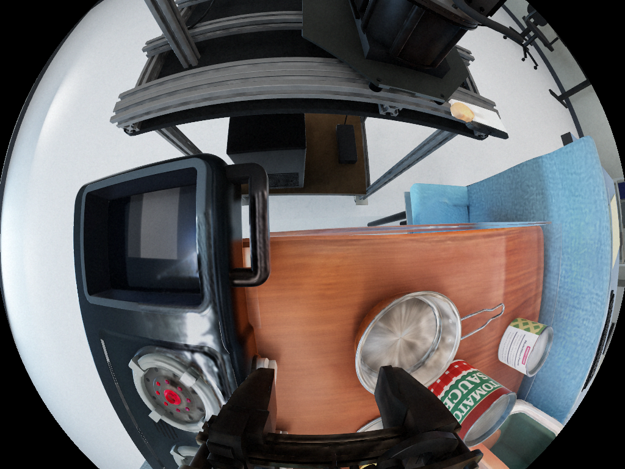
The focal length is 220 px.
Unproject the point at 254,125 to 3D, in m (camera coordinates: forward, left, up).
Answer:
(0.392, 0.116, 0.219)

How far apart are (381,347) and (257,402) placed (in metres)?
0.135

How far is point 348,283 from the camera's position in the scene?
0.560ft

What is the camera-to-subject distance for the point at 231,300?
130 millimetres

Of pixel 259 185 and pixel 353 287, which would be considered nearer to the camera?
pixel 259 185

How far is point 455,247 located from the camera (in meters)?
0.178

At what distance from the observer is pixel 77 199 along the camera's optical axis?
116mm

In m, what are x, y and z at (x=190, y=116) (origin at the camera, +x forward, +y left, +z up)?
(0.189, 0.134, 0.129)

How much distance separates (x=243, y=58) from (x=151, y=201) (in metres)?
0.198

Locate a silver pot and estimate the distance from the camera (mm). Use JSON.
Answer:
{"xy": [405, 329], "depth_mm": 170}

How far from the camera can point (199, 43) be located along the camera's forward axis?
0.194m

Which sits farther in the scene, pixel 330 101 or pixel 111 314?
pixel 330 101

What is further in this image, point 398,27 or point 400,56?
point 400,56

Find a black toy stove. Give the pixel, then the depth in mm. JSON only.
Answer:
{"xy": [184, 319], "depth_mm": 120}

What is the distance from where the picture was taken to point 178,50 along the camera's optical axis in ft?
0.516

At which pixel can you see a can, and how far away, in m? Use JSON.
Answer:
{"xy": [527, 353], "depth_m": 0.131}

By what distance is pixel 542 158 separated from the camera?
18.4 centimetres

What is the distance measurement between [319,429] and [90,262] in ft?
0.894

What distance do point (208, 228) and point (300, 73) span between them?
0.152 metres

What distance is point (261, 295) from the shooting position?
166 millimetres
